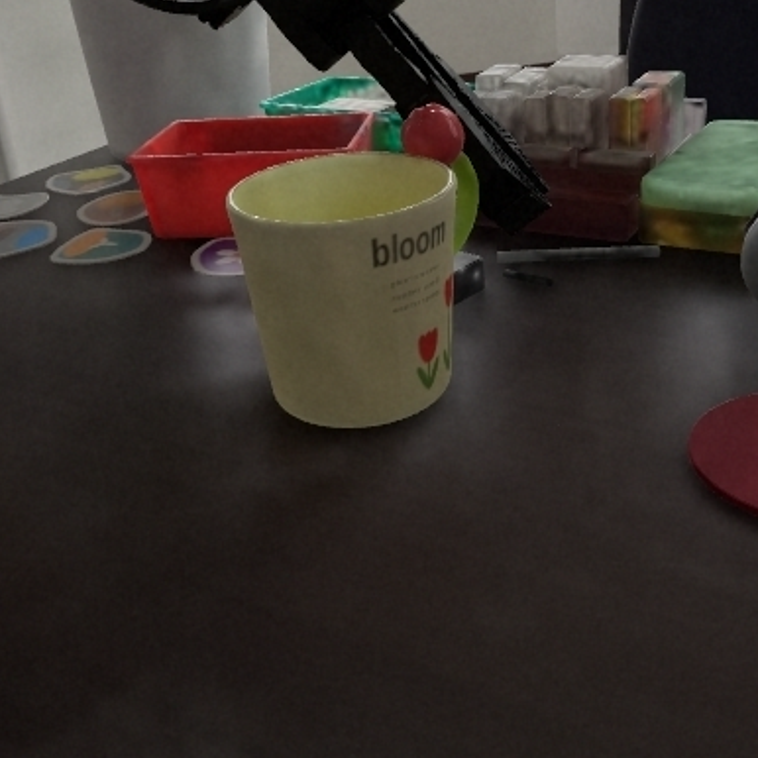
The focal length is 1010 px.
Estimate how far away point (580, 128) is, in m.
0.626
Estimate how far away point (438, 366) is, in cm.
42.7
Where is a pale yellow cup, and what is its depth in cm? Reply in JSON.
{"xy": [340, 297], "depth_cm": 38.9}
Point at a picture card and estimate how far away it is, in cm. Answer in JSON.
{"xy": [101, 246], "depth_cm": 64.9}
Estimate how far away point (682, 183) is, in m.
0.558
